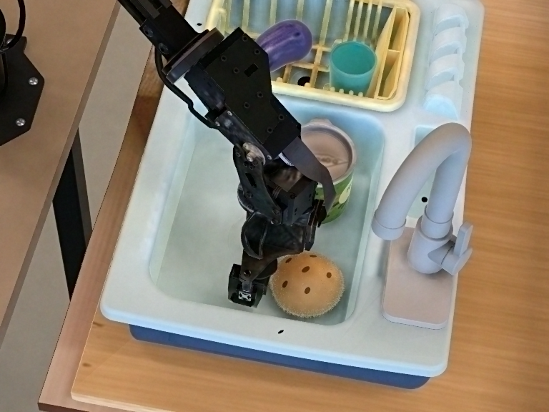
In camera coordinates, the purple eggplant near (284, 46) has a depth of 1.069 meters.
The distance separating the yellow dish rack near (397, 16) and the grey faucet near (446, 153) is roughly 0.348 meters.
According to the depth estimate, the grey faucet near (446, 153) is 0.766 meters from the camera.
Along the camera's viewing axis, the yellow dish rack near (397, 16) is 1.086 meters out.
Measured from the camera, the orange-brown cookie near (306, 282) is 0.946 meters away.
